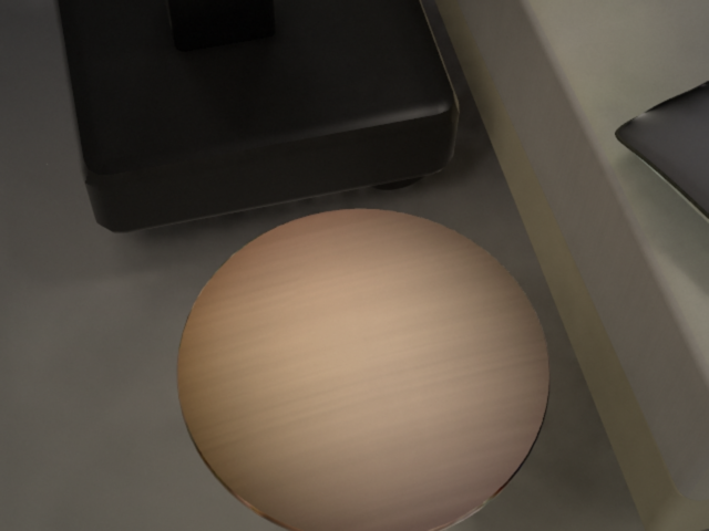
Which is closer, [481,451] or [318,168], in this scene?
[481,451]

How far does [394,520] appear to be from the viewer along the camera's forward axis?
4.497ft

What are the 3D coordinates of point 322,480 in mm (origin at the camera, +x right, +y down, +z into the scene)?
(-36, 246, 1394)

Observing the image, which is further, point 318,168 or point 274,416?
point 318,168

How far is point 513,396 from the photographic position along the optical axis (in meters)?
1.454

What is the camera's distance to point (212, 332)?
1.494 meters

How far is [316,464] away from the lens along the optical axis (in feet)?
4.609

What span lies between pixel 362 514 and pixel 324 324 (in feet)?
0.816

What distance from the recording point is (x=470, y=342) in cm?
149.2

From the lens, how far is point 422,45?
195.4cm

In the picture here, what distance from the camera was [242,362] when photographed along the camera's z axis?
1.473 metres

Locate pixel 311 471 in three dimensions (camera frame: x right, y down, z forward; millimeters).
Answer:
(-49, 237, 1400)

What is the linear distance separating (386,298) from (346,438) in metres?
0.196

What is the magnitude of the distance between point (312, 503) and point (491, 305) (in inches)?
13.33

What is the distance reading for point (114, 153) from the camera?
1832 millimetres

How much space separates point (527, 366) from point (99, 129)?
0.780 metres

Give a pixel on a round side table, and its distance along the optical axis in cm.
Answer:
[348, 407], 144.3 cm
